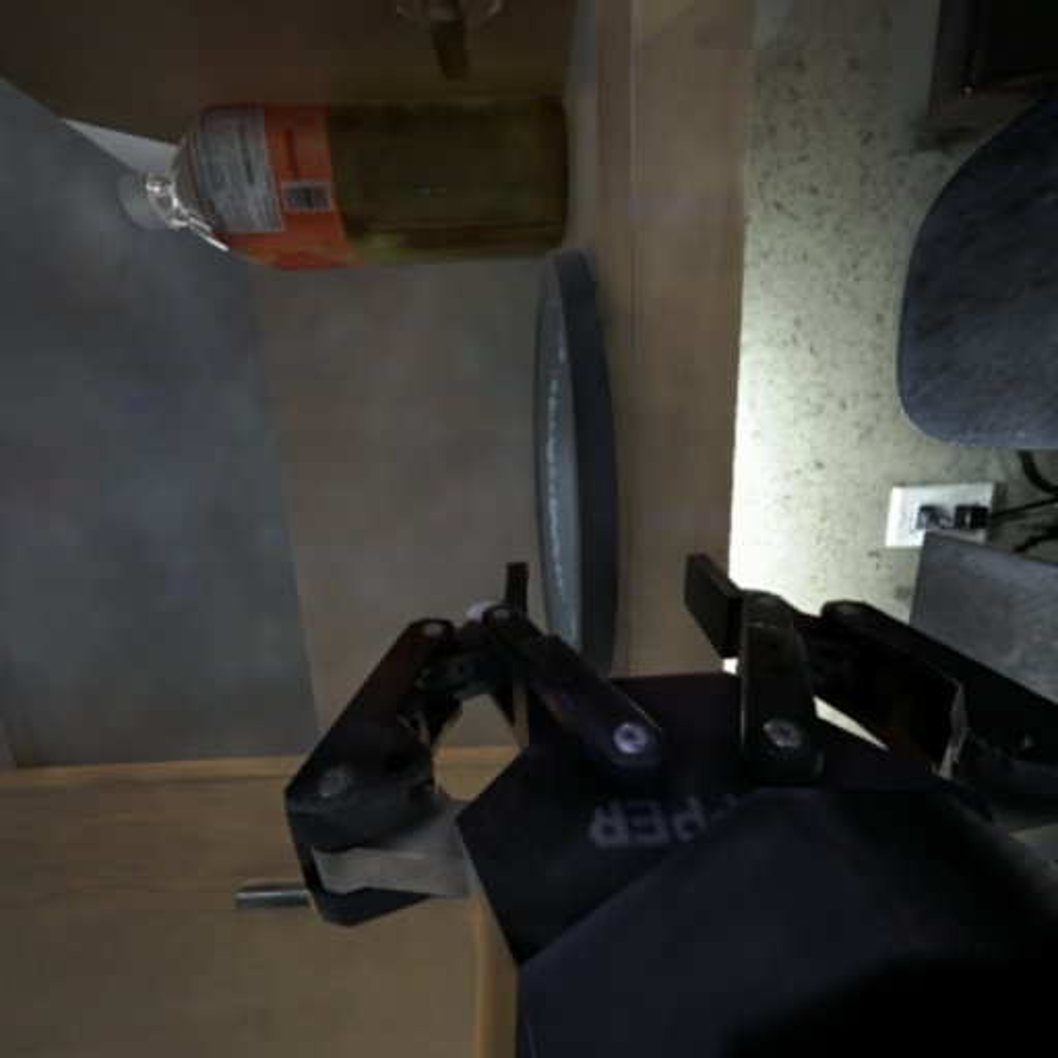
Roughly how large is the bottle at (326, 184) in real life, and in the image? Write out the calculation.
True span ≈ 27.7 cm
Opposite edges: (153, 190), (570, 177)
Apparent span = √((570 - 153)² + (190 - 177)²) = 417 px
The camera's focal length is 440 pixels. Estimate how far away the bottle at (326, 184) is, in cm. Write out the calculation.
Depth = focal length · true span / apparent span = 440 · 27.7 / 417 = 29.2 cm
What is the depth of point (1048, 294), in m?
0.326
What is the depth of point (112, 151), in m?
0.321
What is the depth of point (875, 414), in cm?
49.0
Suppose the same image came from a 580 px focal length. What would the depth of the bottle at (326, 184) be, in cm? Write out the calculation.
Depth = focal length · true span / apparent span = 580 · 27.7 / 417 = 38.5 cm
